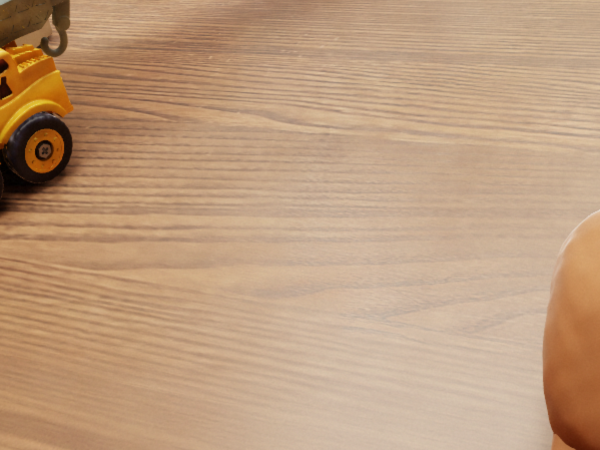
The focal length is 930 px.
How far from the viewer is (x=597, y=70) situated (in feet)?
1.54

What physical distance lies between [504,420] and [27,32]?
299 millimetres

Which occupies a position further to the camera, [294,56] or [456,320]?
[294,56]

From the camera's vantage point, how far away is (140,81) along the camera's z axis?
53.4 cm

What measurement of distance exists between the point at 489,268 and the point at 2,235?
224 mm

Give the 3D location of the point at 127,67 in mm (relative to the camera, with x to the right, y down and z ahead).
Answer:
(-102, -92, 551)

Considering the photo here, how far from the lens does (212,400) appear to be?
33.0 cm

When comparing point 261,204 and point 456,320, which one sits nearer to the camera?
point 456,320

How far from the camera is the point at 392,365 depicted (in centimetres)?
33.2

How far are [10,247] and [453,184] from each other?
20.2cm

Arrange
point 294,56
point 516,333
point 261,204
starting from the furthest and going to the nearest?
point 294,56, point 261,204, point 516,333

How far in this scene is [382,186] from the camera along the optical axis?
41.9cm

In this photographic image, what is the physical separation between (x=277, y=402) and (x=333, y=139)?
168mm

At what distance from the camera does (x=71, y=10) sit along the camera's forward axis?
0.63 metres

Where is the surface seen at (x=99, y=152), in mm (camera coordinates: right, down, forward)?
(-103, -37, 479)

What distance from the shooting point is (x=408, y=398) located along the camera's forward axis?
0.32 metres

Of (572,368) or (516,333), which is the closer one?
(572,368)

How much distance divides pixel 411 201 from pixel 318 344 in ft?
0.30

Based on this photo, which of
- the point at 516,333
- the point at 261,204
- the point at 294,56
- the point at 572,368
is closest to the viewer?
the point at 572,368

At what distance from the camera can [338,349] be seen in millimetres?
342

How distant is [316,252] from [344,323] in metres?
0.05

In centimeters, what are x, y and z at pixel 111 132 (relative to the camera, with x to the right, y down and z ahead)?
(-10.0, -4.9, 49.3)

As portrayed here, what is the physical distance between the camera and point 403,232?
39.2 centimetres
